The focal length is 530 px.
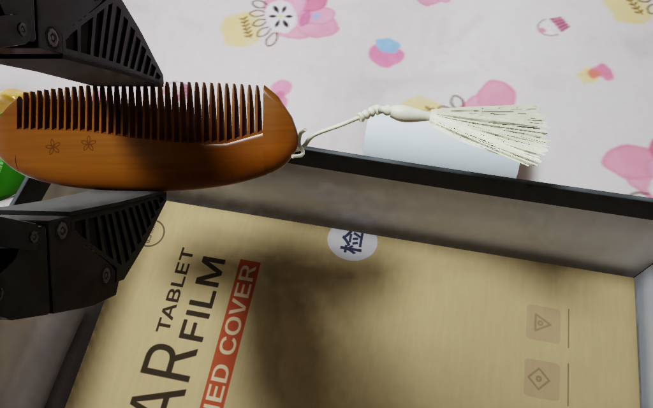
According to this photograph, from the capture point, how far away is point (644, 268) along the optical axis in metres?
0.276

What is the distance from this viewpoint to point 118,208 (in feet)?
0.547

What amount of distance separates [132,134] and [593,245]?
22.4 cm

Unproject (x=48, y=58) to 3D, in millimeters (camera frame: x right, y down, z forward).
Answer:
(-72, -38, 136)

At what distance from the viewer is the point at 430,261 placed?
28.8cm

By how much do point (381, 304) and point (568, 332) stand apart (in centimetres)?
9.6

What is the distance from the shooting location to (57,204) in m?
0.157

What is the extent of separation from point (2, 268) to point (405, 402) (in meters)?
0.199

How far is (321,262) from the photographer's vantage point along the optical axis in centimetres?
29.0

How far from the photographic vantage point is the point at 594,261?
281 mm

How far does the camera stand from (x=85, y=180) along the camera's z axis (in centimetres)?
19.9

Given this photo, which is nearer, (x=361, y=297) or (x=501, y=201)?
(x=501, y=201)

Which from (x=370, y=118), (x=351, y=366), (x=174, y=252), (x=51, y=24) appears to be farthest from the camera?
(x=370, y=118)

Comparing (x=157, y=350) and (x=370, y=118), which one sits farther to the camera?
(x=370, y=118)

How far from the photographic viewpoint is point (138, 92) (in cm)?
19.7

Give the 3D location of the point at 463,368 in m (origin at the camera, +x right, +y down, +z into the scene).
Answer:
(0.069, 0.083, 0.264)

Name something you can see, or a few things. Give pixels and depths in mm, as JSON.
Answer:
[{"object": "brown wooden comb", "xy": [202, 148], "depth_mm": 192}]

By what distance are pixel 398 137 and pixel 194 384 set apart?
0.622ft
